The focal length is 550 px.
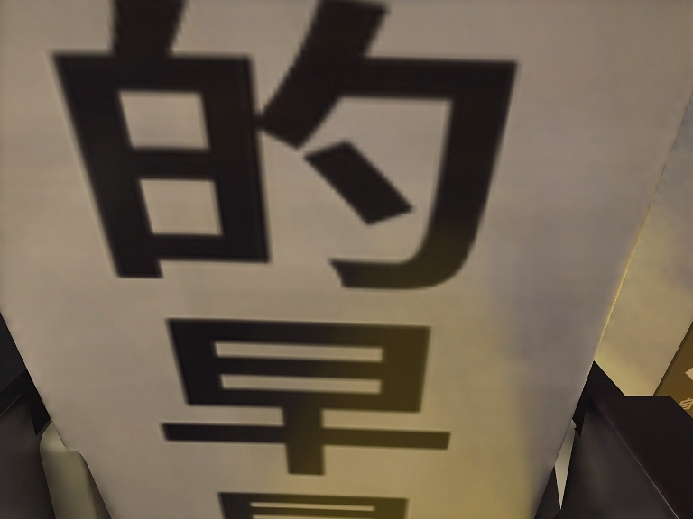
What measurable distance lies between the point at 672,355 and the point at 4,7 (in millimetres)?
222

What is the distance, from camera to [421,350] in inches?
1.29

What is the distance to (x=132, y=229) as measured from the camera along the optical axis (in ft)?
0.093

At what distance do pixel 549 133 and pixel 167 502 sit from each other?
0.039m

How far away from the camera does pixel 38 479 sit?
39mm

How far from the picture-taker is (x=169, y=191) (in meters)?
0.027

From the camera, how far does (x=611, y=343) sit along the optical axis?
22.7 centimetres

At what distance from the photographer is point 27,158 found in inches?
1.03

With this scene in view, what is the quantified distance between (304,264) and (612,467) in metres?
0.023

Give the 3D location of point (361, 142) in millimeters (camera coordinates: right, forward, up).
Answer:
(1, 25, 5)

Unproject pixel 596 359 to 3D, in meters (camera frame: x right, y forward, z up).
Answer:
(0.108, 0.237, -0.043)

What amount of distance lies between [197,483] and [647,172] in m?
0.036

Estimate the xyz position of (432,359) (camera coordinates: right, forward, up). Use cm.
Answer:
(0.5, 3.3, -0.6)

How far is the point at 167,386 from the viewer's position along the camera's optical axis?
0.035m

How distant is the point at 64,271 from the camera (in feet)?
0.099

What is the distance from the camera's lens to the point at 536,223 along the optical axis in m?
0.028
